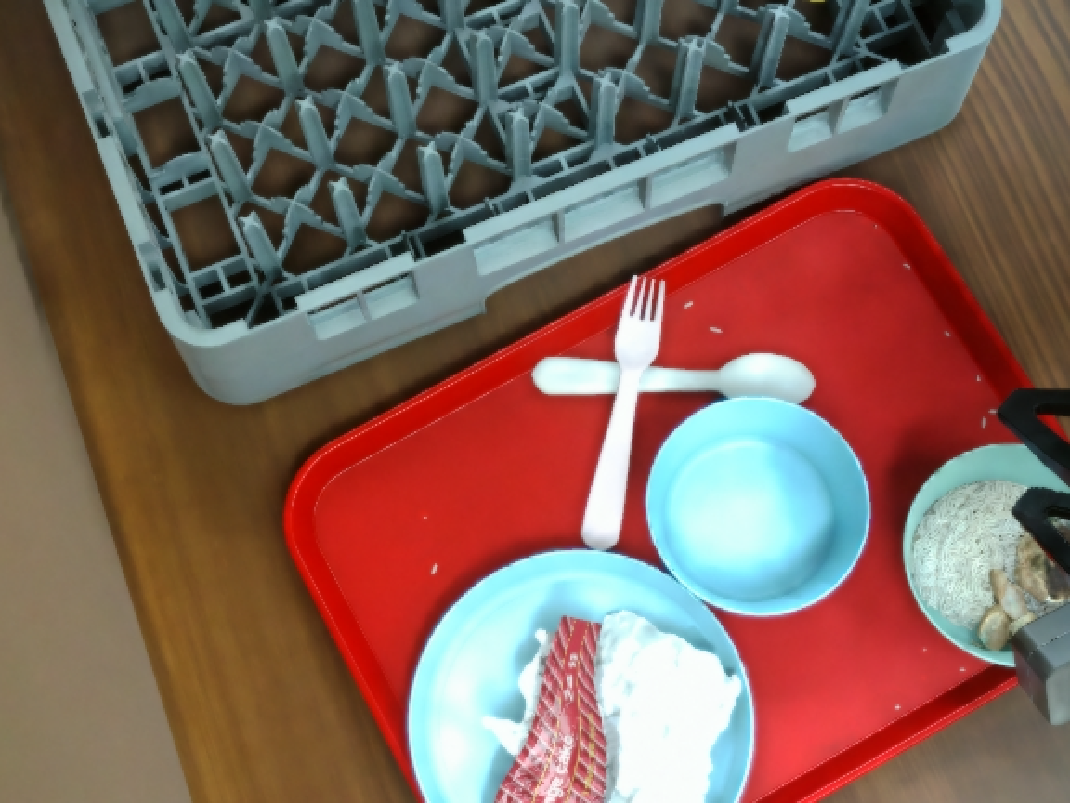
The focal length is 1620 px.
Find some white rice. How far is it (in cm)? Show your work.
Position in the image: (1037, 592)
Edge pixels: (990, 579), (1043, 579)
Apparent size = 1043 - 990 = 53 px
Actual size ≈ 2.8 cm
Depth = focal length * actual size / apparent size = 1620 * 2.8 / 53 = 85.6 cm
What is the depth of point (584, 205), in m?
0.907
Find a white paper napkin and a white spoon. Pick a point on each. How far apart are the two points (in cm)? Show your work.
White paper napkin: pixel (656, 670), depth ≈ 86.9 cm
White spoon: pixel (734, 374), depth ≈ 93.3 cm
Gap across the image ≈ 16.8 cm
Depth gap = 93.3 - 86.9 = 6.4 cm
Straight-line distance = sqrt(gap across the image^2 + depth gap^2) = sqrt(16.8^2 + 6.4^2) = 18.0 cm
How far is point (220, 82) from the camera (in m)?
1.002
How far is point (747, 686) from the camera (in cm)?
87.0
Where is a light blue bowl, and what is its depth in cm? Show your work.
Position in the image: (719, 528)
Edge pixels: (646, 505), (869, 505)
Apparent size = 869 - 646 = 223 px
Actual size ≈ 11.9 cm
Depth = focal length * actual size / apparent size = 1620 * 11.9 / 223 = 86.4 cm
